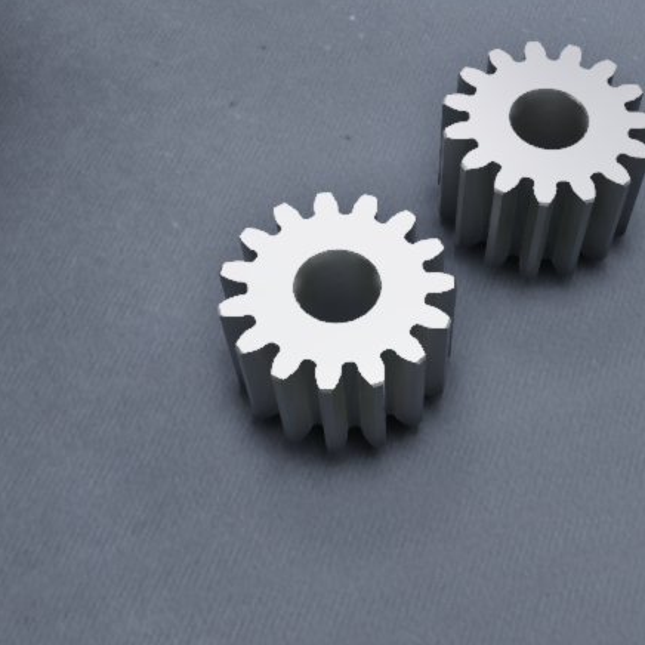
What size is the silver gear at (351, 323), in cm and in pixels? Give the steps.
Actual span ~ 4.0 cm
Opposite edges: (219, 314), (452, 330)
Span in the image = sqrt((452 - 219)**2 + (330 - 314)**2) = 234 px
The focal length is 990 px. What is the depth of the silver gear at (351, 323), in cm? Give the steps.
Distance = focal length * actual span / span in the image = 990 * 4.0 / 234 = 16.9 cm
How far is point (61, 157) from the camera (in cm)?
21.8
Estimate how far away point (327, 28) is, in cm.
23.8
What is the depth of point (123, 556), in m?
0.18
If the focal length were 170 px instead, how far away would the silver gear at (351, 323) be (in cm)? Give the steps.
Distance = focal length * actual span / span in the image = 170 * 4.0 / 234 = 2.9 cm
